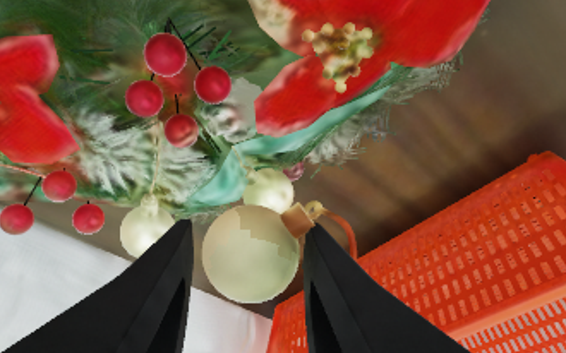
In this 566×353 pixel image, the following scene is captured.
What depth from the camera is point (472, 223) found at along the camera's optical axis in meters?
0.30

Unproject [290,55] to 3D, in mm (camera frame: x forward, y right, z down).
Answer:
(166, 3, -47)

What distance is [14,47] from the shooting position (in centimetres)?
14.7

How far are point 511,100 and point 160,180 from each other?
0.726 ft

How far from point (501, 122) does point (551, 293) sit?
4.53 inches

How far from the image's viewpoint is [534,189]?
11.03 inches

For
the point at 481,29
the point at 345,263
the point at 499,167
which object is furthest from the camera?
the point at 499,167

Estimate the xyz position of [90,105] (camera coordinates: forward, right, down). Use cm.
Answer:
(18.1, -8.2, -3.0)

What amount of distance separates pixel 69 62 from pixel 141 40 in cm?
3.6

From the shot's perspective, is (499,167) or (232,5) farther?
(499,167)

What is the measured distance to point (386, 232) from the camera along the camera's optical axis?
35.1cm

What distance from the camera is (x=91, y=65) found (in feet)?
0.61

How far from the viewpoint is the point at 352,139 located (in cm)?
23.5

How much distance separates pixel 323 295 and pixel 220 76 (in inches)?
3.77

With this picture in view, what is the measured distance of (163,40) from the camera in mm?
135

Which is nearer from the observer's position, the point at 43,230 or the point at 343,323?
the point at 343,323

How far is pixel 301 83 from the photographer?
163 mm

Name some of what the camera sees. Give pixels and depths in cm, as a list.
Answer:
- gold ornament ball [246, 244]: 9.7 cm
- berries [52, 185]: 17.7 cm
- red flower [21, 71]: 15.2 cm
